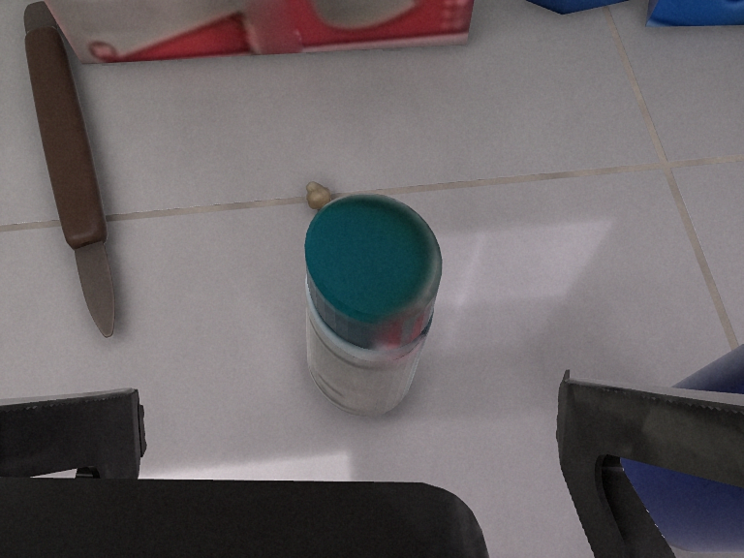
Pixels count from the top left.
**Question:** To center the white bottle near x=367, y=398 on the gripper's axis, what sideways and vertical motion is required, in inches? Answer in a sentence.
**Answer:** The alignment correction needed for the white bottle near x=367, y=398 in the gripper's frame is 0.1 in to the right and 1.4 in down.

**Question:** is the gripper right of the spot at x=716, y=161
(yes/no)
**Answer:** no

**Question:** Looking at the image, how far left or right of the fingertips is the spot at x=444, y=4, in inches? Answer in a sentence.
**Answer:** In the left-right direction, the spot at x=444, y=4 is displaced from the claw by 1.4 in to the right.

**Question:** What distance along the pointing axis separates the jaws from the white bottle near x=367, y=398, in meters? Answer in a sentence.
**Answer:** Along the gripper's pointing direction, the white bottle near x=367, y=398 lies ahead of the fingertips by 0.081 m.

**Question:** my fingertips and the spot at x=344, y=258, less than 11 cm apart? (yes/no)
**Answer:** yes

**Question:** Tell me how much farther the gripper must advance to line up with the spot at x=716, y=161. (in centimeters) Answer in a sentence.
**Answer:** Along the gripper's pointing direction, the spot at x=716, y=161 lies ahead of the fingertips by 17.2 cm.

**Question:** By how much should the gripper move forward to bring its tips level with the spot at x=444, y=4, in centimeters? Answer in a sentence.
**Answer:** Only counting the approach direction, the spot at x=444, y=4 is forward of the fingertip plane by 19.6 cm.

